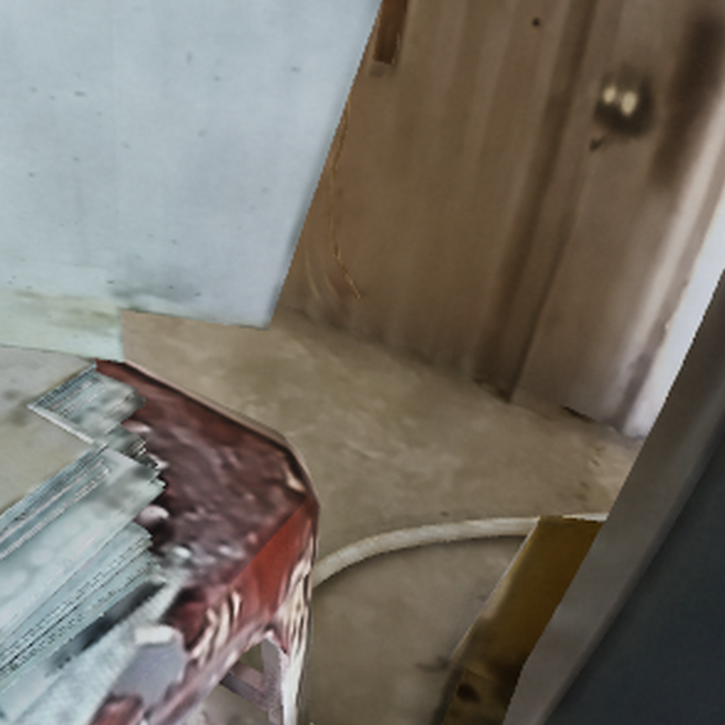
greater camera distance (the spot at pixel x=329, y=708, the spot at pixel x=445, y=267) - The spot at pixel x=445, y=267.
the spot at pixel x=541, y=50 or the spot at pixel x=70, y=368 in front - The spot at pixel x=70, y=368.
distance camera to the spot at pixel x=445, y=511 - 45.5 inches.
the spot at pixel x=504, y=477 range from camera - 49.2 inches.
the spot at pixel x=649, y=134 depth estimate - 46.6 inches.
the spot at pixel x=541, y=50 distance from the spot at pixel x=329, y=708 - 38.5 inches.
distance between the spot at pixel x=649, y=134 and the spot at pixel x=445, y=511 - 25.8 inches.
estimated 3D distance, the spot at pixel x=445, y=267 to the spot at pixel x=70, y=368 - 42.9 inches.
